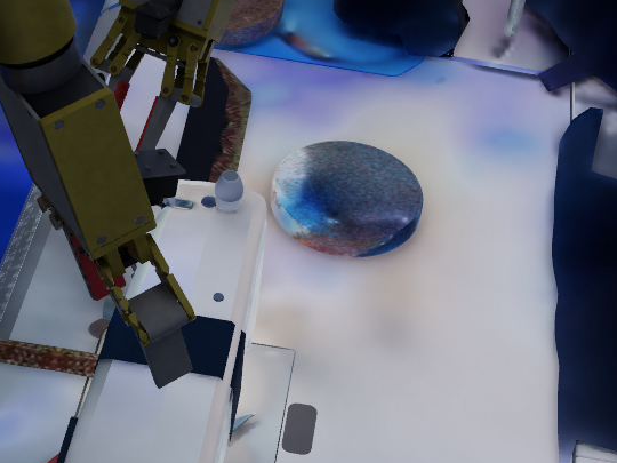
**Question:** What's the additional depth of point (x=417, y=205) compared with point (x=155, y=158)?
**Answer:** 0.64 metres.

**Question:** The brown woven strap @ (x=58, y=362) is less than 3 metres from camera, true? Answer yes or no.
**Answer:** Yes.

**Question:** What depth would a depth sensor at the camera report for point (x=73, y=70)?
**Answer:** 0.76 metres.

